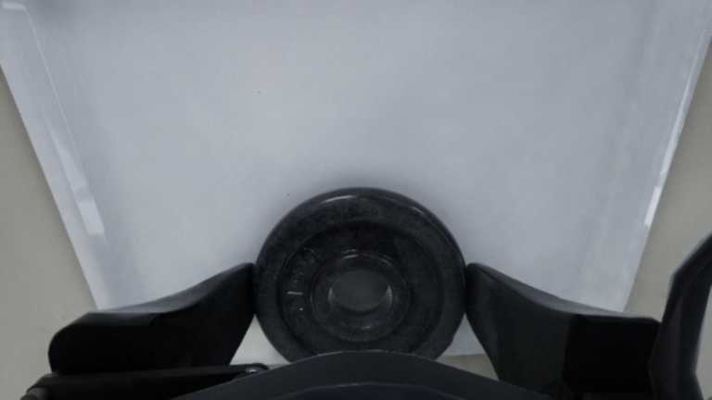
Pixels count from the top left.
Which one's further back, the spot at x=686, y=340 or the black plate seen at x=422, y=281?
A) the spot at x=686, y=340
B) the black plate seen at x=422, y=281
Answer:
B
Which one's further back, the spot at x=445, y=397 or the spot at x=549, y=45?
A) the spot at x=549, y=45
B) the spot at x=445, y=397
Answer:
A
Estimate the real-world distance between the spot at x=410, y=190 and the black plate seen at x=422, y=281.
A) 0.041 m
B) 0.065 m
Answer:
A
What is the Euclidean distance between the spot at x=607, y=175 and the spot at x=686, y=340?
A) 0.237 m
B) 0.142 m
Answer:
B
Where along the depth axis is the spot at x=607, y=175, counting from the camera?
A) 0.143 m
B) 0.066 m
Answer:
A
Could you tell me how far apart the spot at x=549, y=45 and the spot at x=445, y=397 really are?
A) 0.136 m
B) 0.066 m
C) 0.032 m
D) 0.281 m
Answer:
A
